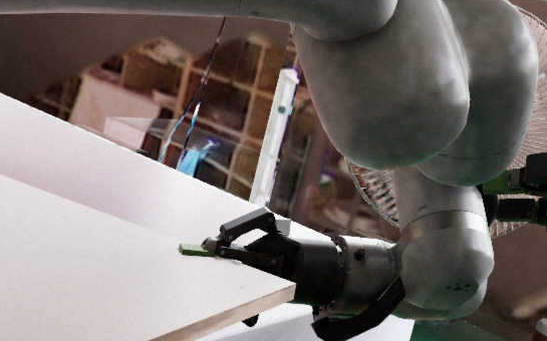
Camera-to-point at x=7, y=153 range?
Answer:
1645mm
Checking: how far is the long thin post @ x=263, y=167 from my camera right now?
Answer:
2649mm
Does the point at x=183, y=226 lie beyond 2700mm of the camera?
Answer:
No
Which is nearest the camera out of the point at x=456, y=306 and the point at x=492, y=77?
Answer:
The point at x=492, y=77
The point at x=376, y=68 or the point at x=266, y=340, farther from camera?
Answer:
The point at x=266, y=340
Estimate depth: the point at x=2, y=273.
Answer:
799mm
